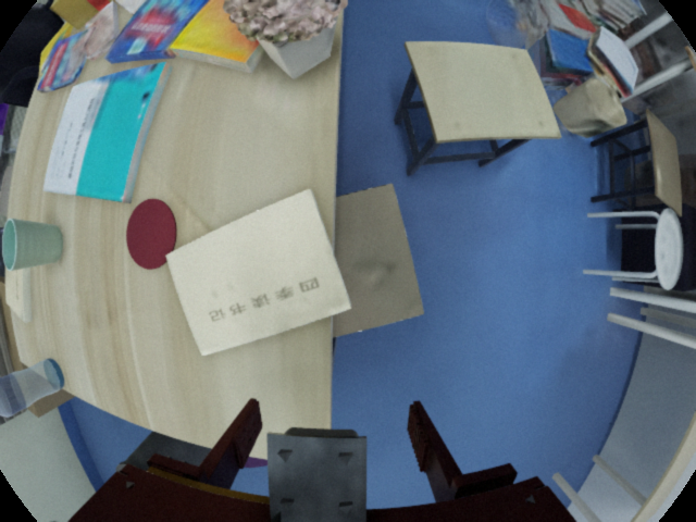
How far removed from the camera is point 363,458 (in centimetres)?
6.1

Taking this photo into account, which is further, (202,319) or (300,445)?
(202,319)

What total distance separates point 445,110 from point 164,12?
1.960ft

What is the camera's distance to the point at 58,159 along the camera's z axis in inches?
10.47

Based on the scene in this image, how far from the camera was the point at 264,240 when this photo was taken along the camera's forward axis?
273mm

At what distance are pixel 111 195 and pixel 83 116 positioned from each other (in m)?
0.19

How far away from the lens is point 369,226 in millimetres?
567

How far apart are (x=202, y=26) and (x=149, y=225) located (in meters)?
0.28

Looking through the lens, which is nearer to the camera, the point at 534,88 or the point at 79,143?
the point at 79,143

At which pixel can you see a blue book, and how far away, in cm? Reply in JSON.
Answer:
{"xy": [152, 15], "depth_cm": 24.7}

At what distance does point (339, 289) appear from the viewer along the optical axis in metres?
0.28

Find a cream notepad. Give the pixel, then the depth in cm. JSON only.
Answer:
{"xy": [262, 297], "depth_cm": 27.6}

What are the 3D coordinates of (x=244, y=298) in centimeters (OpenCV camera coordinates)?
(-10.8, 3.9, 27.6)

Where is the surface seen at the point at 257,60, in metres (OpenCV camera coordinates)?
(-0.112, -0.247, 0.270)

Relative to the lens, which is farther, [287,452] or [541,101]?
[541,101]

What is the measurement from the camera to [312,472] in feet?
0.20

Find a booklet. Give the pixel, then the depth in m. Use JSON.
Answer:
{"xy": [95, 128], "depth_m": 0.264}

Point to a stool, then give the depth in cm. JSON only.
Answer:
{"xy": [489, 83], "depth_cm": 54.2}

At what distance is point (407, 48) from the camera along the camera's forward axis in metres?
0.54

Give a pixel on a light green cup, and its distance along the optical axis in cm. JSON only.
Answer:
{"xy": [42, 236], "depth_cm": 24.2}

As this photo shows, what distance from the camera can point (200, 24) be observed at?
25.0cm

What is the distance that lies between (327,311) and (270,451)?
0.21m

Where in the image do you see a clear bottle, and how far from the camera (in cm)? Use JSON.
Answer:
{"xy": [56, 378], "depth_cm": 28.0}
